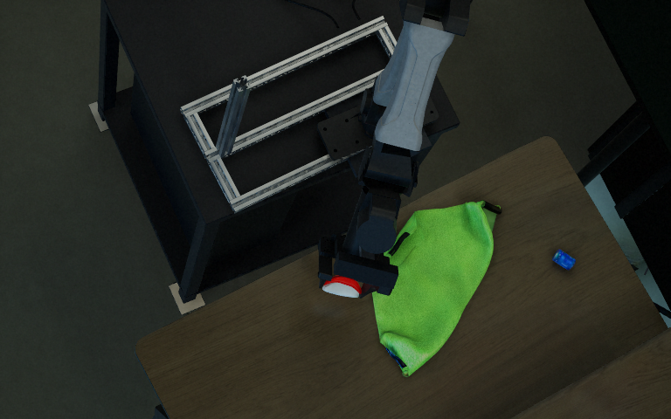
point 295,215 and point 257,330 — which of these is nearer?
point 257,330

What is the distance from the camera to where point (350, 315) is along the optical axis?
7.560 feet

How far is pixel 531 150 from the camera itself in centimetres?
243.9

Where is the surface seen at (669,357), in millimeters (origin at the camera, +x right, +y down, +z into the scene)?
(518, 229, 2239)

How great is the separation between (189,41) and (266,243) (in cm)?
62.8

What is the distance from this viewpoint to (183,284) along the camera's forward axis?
2820 mm

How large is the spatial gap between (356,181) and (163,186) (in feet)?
1.299

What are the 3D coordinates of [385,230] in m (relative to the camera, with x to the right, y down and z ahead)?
(0.071, 0.029, 2.045)

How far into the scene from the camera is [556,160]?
2.442 metres

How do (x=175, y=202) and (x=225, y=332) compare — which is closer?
(x=225, y=332)

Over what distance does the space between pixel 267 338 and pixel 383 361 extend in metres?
0.187

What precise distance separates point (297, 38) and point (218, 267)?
62.6 cm

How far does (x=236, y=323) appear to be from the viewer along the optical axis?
2270 millimetres

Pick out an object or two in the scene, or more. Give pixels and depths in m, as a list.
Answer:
- green cloth [433,298]: 2.333 m

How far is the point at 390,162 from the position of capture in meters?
2.073

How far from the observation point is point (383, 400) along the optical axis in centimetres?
227.3

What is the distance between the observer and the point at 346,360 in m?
2.282

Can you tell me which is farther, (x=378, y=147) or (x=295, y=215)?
(x=295, y=215)
